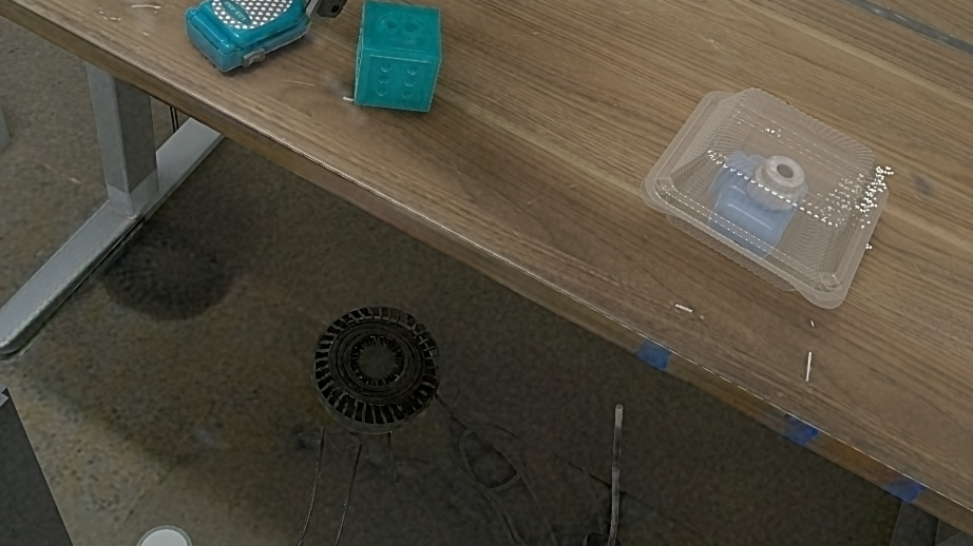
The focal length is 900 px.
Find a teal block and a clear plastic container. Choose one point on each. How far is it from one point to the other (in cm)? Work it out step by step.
Teal block: at (411, 53), depth ≈ 61.9 cm
Clear plastic container: at (748, 203), depth ≈ 58.0 cm
Offset in the image plane ≈ 24.2 cm
Depth offset = 61.9 − 58.0 = 3.9 cm
Distance = √(offset in the image plane² + depth offset²) = √(24.2² + 3.9²) = 24.5 cm
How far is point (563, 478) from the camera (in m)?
1.45
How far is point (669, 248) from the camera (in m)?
0.62
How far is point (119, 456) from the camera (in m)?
1.35
